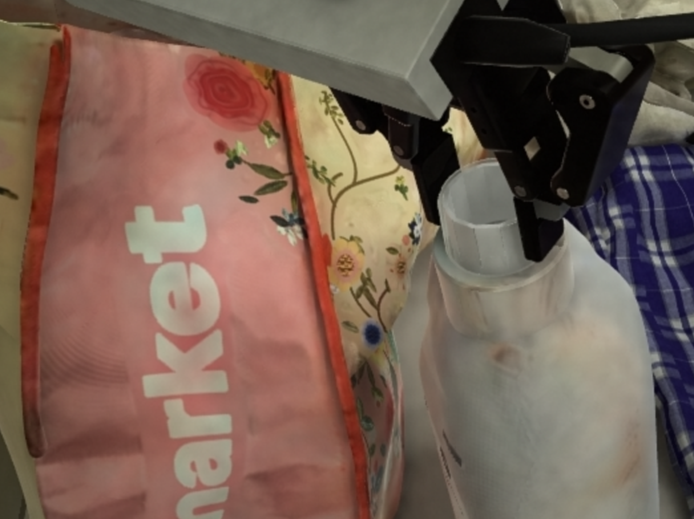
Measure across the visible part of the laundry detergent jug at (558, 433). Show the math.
Real span ~ 10.3 cm
Opposite edges: (434, 440), (655, 428)
Span in the image = sqrt((655 - 434)**2 + (440 - 428)**2) = 221 px
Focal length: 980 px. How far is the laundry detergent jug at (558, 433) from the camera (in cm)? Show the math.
Distance from the camera = focal length * real span / span in the image = 980 * 10.3 / 221 = 45.7 cm
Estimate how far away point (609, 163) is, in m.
0.337
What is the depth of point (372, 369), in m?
0.614
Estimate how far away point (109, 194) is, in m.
0.492
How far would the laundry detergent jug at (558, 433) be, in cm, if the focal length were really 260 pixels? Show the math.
Distance from the camera = focal length * real span / span in the image = 260 * 10.3 / 221 = 12.1 cm
